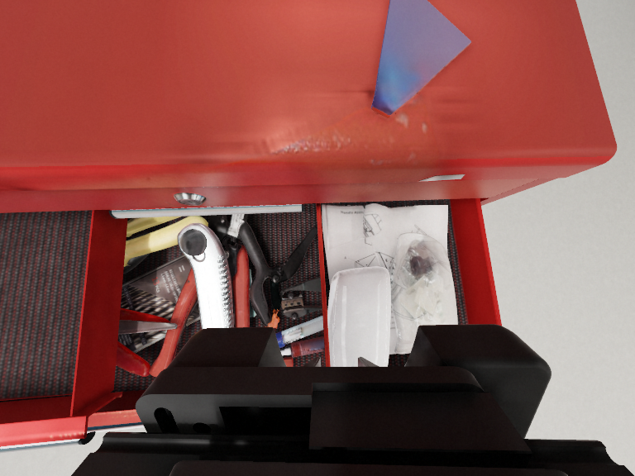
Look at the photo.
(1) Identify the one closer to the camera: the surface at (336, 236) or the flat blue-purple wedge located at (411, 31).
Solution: the flat blue-purple wedge located at (411, 31)
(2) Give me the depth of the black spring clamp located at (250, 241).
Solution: 242mm
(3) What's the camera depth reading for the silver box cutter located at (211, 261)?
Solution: 221mm
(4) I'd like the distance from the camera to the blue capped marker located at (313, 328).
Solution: 238mm
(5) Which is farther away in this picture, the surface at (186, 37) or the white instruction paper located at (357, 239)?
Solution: the white instruction paper located at (357, 239)
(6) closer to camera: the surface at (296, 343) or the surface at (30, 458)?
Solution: the surface at (296, 343)
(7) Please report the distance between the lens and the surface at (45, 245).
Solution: 208mm
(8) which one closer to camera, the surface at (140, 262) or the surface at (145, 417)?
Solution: the surface at (145, 417)
